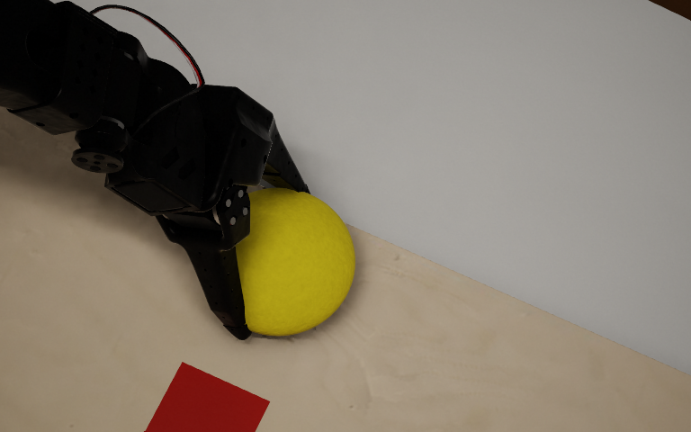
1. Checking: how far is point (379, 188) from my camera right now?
1.35 meters
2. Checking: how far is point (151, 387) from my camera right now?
1.29 meters
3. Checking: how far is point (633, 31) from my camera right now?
1.39 meters
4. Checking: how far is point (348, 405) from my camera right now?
1.30 meters
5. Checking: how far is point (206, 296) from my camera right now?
1.28 meters
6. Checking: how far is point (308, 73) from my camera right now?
1.37 meters
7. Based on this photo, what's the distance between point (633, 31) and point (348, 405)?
0.26 meters
